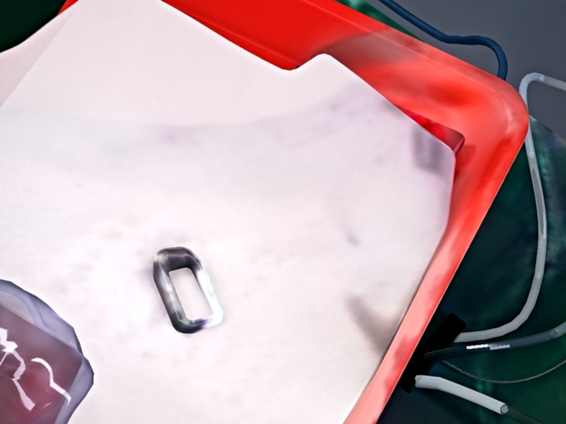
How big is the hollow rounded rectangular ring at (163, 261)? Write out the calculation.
Real size: about 4.0 cm
Opposite edges: (168, 247), (203, 330)
Size in pixels = sqrt((203 - 168)^2 + (330 - 247)^2) = 90 px
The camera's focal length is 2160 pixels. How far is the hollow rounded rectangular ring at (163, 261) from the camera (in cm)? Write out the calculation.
Depth = focal length * real size / size in pixels = 2160 * 4.0 / 90 = 96.0 cm
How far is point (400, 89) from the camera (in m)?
1.022
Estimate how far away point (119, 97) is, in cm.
99.0
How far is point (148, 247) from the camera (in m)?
0.967
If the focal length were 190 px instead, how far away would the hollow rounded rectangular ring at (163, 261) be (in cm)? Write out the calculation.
Depth = focal length * real size / size in pixels = 190 * 4.0 / 90 = 8.4 cm
